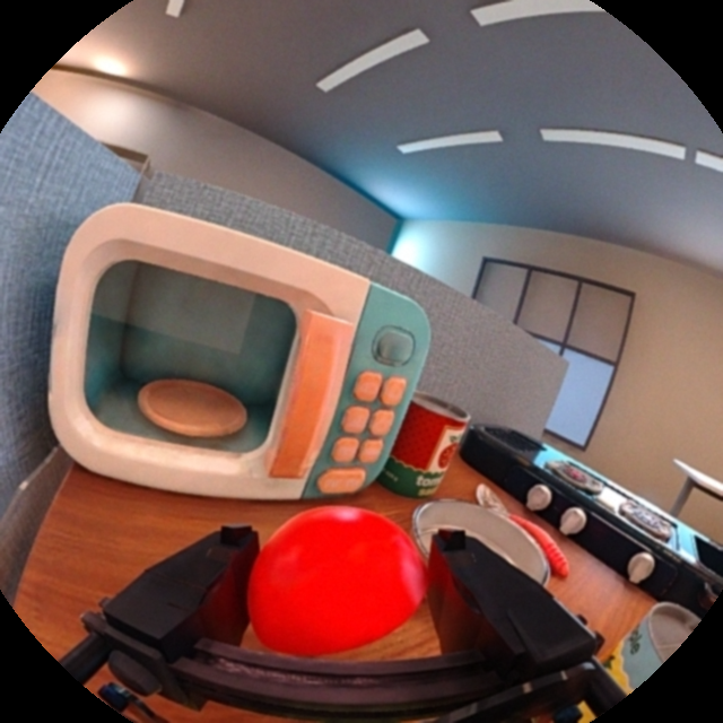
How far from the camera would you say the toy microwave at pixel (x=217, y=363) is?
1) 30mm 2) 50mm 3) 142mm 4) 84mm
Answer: 3
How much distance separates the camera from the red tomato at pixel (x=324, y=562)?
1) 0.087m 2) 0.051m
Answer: 2
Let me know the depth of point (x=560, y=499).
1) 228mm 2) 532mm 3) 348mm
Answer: 1
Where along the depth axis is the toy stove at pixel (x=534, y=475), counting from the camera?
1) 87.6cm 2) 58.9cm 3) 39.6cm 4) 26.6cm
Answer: 4
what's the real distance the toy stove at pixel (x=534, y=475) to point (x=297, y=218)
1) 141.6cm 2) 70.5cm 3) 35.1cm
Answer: 3
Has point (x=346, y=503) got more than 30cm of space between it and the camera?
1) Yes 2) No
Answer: 2
